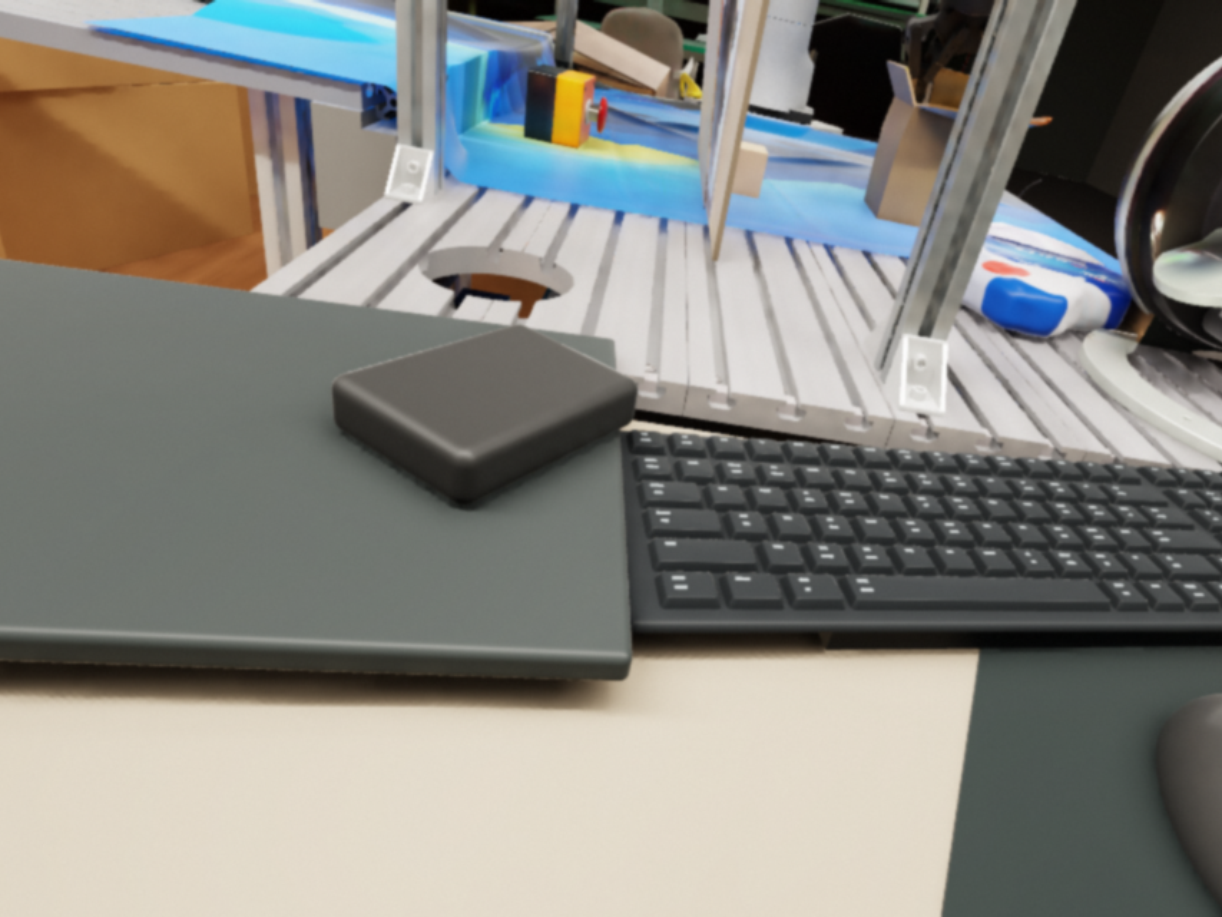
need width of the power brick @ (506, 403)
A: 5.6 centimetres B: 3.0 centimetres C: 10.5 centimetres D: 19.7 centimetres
C
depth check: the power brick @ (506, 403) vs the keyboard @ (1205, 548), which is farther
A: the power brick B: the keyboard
B
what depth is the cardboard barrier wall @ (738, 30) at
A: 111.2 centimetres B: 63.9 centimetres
B
